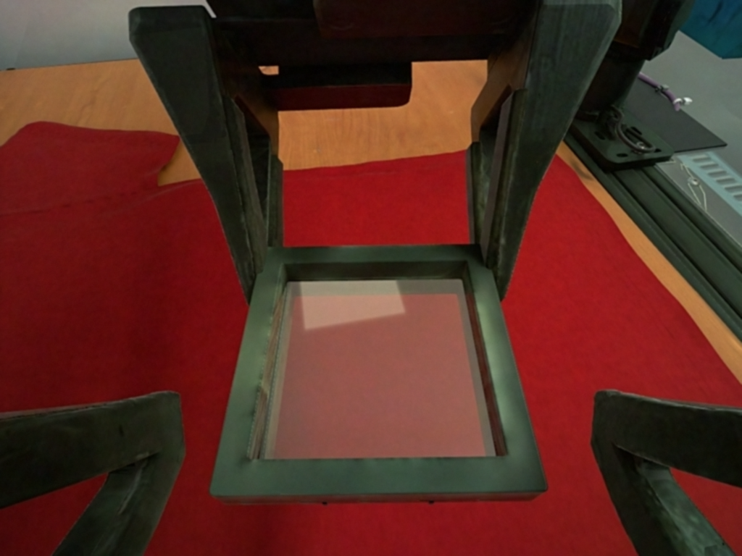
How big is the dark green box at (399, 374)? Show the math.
True span ≈ 6.8 cm
Edge pixels: (234, 377), (518, 372)
Span in the image = √((518 − 234)² + (377 − 372)²) = 284 px
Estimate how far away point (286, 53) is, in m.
0.128
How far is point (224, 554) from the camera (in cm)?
19.3
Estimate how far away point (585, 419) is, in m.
0.232
